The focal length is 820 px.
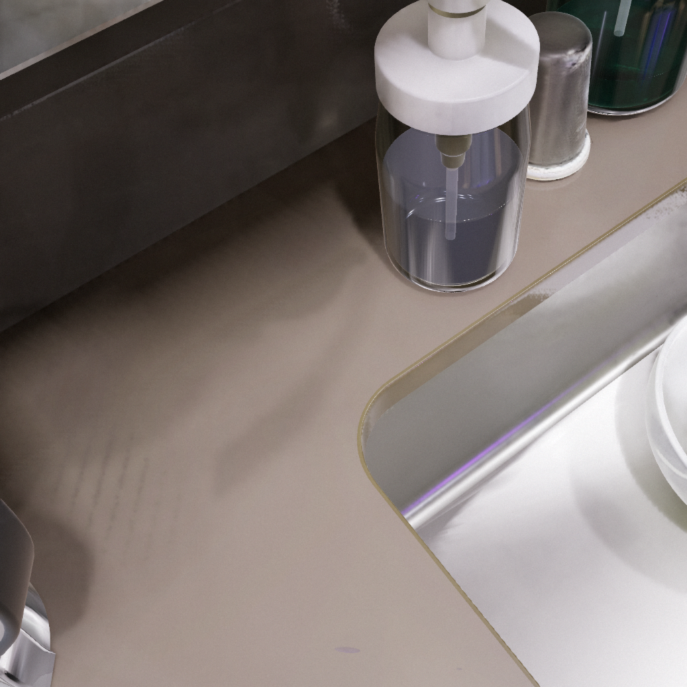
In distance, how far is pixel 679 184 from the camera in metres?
0.395

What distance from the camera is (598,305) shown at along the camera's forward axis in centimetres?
47.9

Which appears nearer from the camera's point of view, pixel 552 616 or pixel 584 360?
pixel 552 616

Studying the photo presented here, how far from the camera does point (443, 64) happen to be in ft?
0.929

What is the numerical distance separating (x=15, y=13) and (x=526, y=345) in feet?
0.976

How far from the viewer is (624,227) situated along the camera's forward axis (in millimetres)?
387

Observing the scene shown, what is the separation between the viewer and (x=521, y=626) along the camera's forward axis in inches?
18.49

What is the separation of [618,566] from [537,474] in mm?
71

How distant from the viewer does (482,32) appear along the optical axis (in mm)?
279

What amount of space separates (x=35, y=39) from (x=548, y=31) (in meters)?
0.214

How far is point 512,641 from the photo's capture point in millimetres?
466

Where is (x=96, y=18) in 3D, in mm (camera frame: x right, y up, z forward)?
(-98, 129, 325)

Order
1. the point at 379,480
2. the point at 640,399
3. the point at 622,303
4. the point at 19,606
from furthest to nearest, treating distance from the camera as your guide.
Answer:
the point at 640,399
the point at 622,303
the point at 379,480
the point at 19,606

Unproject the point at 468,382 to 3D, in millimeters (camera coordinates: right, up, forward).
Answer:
(67, -21, 440)

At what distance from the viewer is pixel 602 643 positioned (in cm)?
46.3

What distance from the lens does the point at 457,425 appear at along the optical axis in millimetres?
470

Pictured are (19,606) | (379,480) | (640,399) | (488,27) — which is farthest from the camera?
(640,399)

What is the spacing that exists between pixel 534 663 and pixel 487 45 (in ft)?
1.105

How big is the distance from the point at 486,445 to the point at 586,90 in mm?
232

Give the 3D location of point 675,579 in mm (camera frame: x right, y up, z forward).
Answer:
(196, -139, 482)

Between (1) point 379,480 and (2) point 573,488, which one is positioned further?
(2) point 573,488

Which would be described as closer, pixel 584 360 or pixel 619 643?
pixel 619 643

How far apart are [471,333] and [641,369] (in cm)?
23.5
